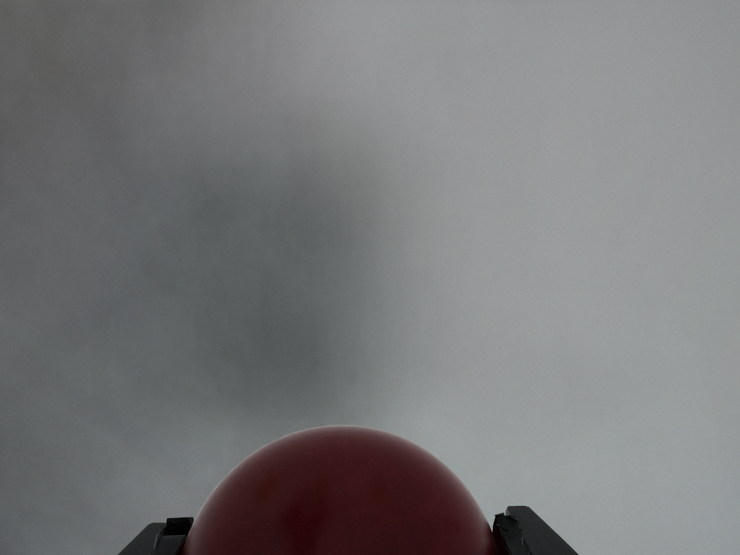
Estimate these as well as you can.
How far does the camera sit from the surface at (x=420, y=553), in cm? 7.5 centimeters
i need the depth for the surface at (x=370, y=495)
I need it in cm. 7.7 centimeters
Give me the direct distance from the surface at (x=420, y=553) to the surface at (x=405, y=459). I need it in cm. 1.1 centimeters
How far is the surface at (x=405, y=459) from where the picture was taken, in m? 0.083 meters
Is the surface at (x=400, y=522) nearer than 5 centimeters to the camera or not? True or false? false
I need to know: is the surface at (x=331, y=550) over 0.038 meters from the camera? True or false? true
